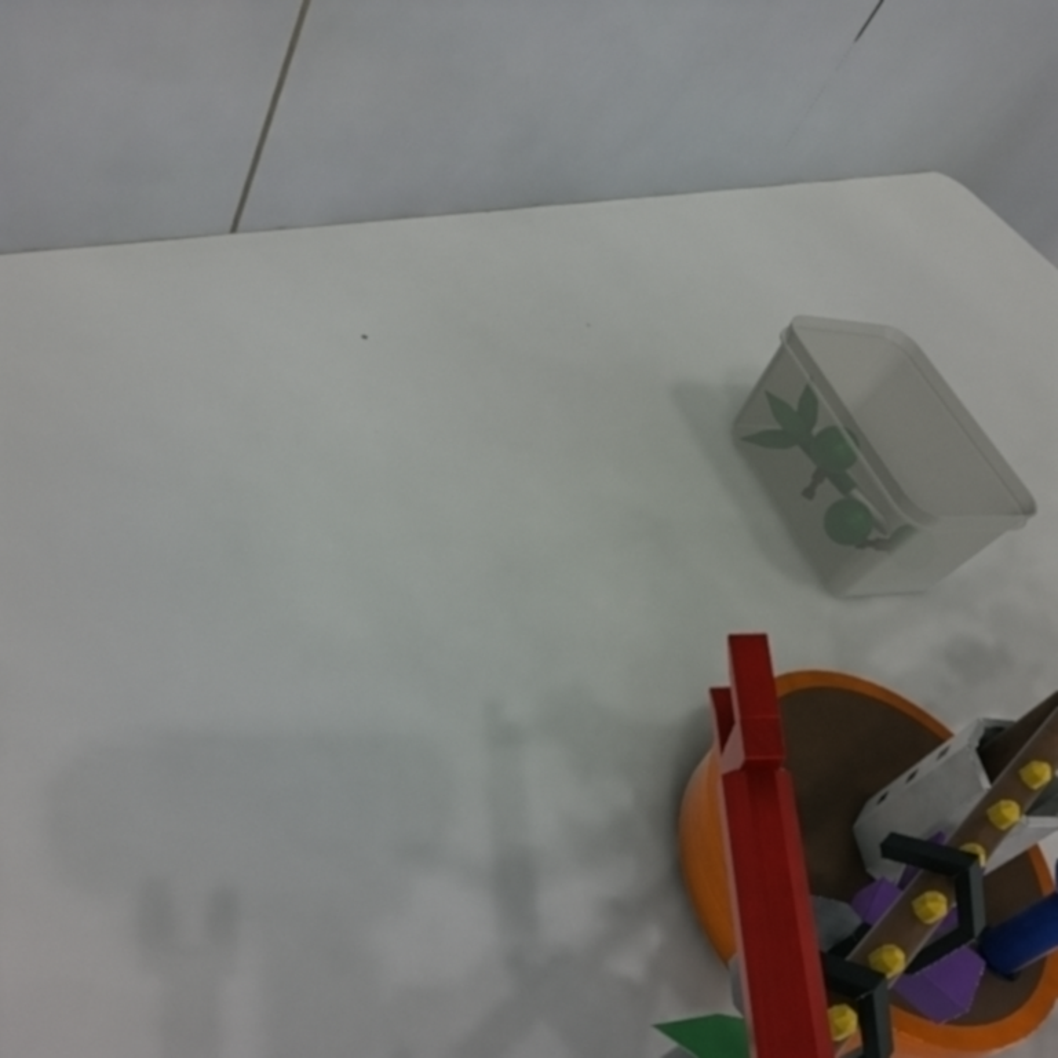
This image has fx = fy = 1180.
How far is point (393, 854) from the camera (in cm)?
34.3
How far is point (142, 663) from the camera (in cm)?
34.8
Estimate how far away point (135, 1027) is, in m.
0.283
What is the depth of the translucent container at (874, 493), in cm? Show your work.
True size ≈ 13.2 cm
Opposite edges: (786, 326), (950, 574)
Apparent size = √((950 - 786)² + (574 - 326)²) = 297 px
Depth = focal length × true size / apparent size = 1180 × 13.2 / 297 = 52.4 cm
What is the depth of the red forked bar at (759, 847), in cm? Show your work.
True size ≈ 1.3 cm
Opposite edges: (724, 852), (801, 843)
Apparent size = √((801 - 724)² + (852 - 843)²) = 78 px
Depth = focal length × true size / apparent size = 1180 × 1.3 / 78 = 19.7 cm
